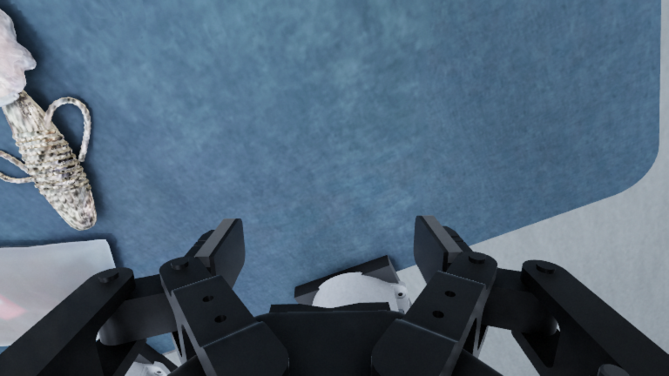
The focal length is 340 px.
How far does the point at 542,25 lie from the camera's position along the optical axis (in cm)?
37.9

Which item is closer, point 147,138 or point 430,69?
point 430,69

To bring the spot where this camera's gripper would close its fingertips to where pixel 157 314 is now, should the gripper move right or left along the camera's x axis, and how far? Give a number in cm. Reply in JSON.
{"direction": "left", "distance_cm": 5.1}

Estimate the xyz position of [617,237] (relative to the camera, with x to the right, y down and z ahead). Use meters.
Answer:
(1.296, 0.226, 1.548)

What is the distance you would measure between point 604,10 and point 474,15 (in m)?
0.144

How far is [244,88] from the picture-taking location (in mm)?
404

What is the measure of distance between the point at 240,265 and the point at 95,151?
409mm

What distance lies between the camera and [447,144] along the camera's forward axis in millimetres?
453

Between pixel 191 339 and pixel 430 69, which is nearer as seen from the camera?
pixel 191 339

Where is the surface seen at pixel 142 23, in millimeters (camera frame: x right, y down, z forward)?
(-207, -178, 364)

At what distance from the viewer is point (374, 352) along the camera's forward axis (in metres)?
0.060

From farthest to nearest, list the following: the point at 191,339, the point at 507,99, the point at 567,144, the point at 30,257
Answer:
the point at 30,257
the point at 567,144
the point at 507,99
the point at 191,339

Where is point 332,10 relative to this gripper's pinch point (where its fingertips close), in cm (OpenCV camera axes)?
(0.0, -21.3, 20.9)

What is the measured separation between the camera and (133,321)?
9.9cm

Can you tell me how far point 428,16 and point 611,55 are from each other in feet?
0.746

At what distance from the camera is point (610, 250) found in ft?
5.215

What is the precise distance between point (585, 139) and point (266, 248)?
0.483 meters

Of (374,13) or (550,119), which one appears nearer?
(374,13)

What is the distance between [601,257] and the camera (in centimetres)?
161.2

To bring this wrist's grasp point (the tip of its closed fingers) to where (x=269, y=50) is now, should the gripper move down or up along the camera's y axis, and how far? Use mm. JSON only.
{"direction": "up", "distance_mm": 177}

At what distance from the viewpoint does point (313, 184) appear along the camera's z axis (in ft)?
1.570

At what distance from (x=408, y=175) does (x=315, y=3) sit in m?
0.246

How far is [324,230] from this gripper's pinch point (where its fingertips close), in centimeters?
37.1

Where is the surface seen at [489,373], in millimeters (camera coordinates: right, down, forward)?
(30, 36, 66)

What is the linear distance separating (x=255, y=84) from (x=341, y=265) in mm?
316

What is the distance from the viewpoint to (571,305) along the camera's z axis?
0.276 ft

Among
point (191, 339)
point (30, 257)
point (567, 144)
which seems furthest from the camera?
point (30, 257)
